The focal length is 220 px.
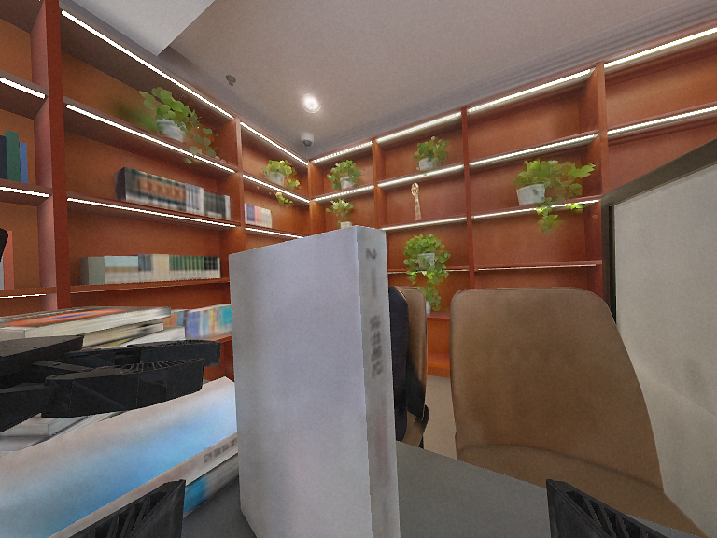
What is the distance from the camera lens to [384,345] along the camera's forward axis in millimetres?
108

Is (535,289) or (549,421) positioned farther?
(535,289)

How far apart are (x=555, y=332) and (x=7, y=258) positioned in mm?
2015

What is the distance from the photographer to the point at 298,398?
0.131 meters

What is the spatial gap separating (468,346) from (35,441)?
82.1cm

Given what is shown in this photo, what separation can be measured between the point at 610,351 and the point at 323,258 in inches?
31.71

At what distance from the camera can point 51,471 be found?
0.187 meters

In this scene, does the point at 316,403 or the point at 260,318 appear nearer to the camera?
the point at 316,403

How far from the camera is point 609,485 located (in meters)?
0.466

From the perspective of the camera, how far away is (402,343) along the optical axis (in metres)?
0.724

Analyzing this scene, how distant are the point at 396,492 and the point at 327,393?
0.196ft

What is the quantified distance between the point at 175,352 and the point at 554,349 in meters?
0.837

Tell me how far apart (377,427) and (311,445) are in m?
0.049

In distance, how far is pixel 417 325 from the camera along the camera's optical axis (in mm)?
798

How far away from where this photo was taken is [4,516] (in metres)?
0.152

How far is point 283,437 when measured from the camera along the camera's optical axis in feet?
0.473

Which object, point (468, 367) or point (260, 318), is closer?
point (260, 318)

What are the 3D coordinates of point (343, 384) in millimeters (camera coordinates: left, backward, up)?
(7, -105, -55)

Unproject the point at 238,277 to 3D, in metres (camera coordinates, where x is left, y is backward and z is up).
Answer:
(0.101, -0.186, -0.007)

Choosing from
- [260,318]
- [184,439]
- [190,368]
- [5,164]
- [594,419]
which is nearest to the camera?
[260,318]

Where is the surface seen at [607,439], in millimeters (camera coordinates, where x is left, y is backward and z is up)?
(-582, -515, -398)

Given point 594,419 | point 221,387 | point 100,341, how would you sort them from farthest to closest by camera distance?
point 594,419
point 100,341
point 221,387

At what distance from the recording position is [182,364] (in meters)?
0.180
